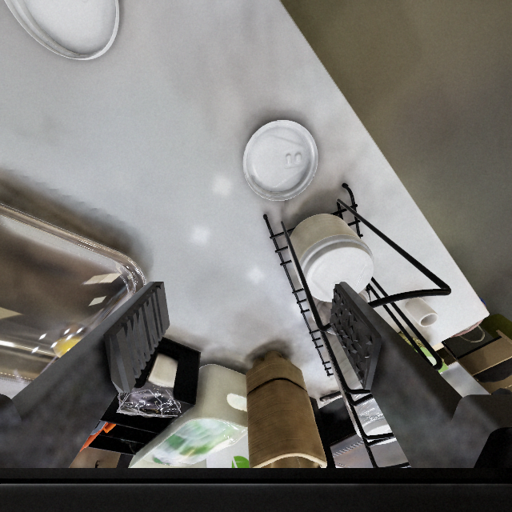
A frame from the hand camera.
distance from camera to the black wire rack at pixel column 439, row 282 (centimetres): 15
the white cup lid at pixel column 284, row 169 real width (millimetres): 94
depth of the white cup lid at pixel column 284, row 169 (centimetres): 30
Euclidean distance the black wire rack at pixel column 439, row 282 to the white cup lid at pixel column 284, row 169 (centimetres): 22
